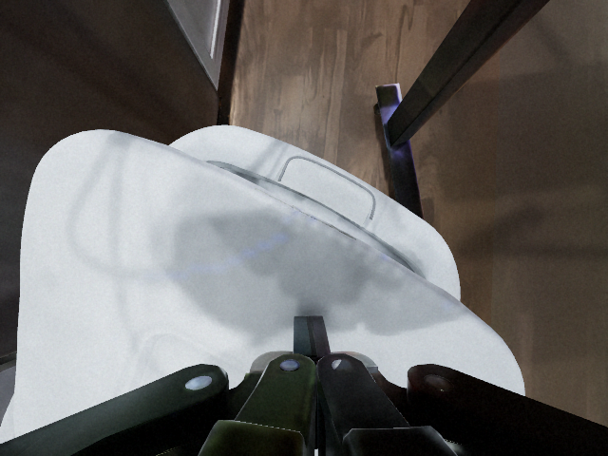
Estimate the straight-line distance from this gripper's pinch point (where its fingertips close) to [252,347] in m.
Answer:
0.03

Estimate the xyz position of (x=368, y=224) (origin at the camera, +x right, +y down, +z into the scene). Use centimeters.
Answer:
(5.5, -0.3, 18.1)

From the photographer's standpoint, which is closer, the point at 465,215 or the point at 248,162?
the point at 248,162

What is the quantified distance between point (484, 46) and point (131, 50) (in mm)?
579

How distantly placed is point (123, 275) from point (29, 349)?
0.349 ft

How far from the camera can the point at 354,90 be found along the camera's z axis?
0.80 m

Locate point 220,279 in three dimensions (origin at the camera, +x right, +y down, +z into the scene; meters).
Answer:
(-0.038, 0.024, 0.096)

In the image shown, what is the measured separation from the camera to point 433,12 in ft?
2.71

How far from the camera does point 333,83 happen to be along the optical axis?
2.630 feet

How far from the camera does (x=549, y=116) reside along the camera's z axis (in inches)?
31.48

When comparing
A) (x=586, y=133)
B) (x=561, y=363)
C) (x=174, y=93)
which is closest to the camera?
(x=174, y=93)

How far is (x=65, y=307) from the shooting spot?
0.379 feet

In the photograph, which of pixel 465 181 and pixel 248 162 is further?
pixel 465 181

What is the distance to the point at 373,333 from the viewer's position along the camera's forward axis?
91 mm

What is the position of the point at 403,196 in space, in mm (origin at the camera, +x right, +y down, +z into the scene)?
(321, -103, 680)

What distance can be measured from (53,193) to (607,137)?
1.48 meters

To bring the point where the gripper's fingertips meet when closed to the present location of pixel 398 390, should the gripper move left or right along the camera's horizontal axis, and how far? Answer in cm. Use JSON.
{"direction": "right", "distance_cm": 1.9}

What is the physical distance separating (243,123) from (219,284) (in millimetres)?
830

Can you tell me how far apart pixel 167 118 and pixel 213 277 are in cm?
50.8

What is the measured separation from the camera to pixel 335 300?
9.1cm

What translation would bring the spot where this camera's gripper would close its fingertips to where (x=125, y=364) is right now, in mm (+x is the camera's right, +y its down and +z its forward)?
(-101, 26, 23)

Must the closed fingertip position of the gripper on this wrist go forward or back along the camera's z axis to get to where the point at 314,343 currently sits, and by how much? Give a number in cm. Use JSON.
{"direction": "back", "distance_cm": 2.7}

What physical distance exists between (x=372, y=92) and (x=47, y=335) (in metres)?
0.98

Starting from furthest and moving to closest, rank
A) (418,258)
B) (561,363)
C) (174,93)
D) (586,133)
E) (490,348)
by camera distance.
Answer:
(586,133) > (561,363) > (174,93) > (418,258) > (490,348)

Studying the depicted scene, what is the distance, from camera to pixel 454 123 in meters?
0.80

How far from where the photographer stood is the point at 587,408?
2.387 ft

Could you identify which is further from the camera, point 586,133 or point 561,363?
point 586,133
